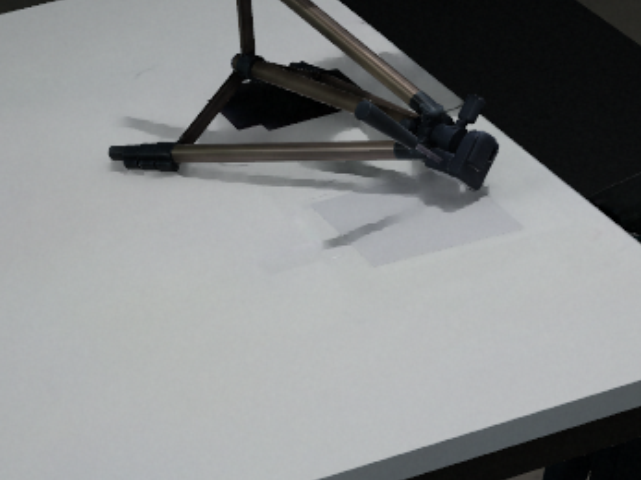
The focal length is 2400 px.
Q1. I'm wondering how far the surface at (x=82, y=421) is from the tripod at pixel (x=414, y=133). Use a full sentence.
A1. The straight-line distance between the tripod at pixel (x=414, y=133) and the surface at (x=82, y=421) is 1.7 ft.

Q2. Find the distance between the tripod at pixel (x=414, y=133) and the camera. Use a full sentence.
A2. From the viewpoint of this photo, the tripod at pixel (x=414, y=133) is 7.8 ft away.

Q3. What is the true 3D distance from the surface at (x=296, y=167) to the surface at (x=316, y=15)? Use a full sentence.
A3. In the real scene, the surface at (x=296, y=167) and the surface at (x=316, y=15) are separated by 0.5 ft, point to point.

